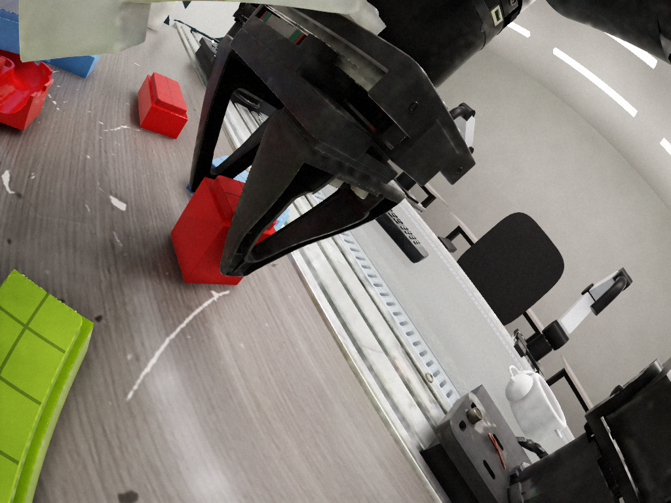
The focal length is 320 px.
[request] Estimate how far from the lens the surface at (231, 365) is.
A. 5.9 centimeters
B. 1.3 centimeters
C. 12.4 centimeters
D. 2.8 centimeters
[reply] C
[request] Estimate how far from the lens the black remote control seen at (407, 247) is.
A. 83.6 centimeters
B. 171.6 centimeters
C. 40.7 centimeters
D. 19.8 centimeters
[reply] C
[request] Estimate how far from the lens the red toy brick seen at (162, 96) is.
A. 5.7 centimeters
B. 10.4 centimeters
C. 18.7 centimeters
[reply] C
